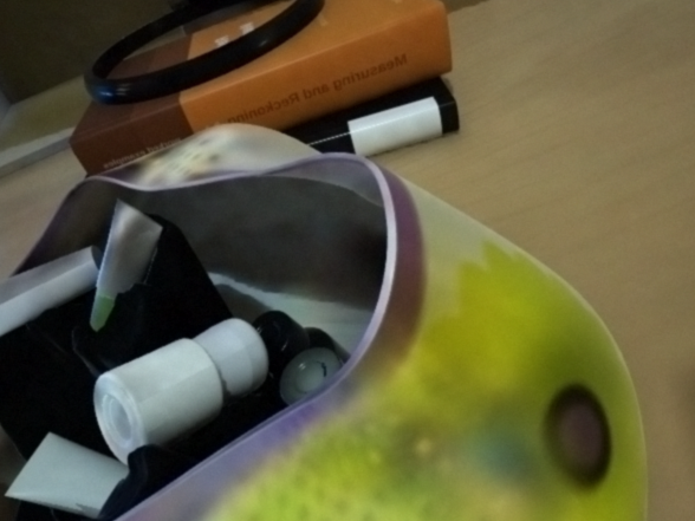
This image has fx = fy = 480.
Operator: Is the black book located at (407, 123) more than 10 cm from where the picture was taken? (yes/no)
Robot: Yes
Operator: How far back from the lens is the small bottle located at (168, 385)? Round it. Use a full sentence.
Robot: In camera coordinates, the small bottle located at (168, 385) has a depth of 10 cm.
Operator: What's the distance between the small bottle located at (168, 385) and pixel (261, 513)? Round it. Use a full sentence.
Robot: Pixel (261, 513) lies at a distance from the small bottle located at (168, 385) of about 4 cm.
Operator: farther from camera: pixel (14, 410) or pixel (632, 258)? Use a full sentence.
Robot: Ranking pixel (14, 410) and pixel (632, 258) by depth, the farther comes out as pixel (632, 258).
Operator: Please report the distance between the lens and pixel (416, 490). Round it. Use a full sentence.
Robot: The depth of pixel (416, 490) is 7 cm.
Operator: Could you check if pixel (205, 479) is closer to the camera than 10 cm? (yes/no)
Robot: Yes
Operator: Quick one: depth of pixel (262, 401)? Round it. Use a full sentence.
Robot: From the viewpoint of this photo, pixel (262, 401) is 12 cm away.
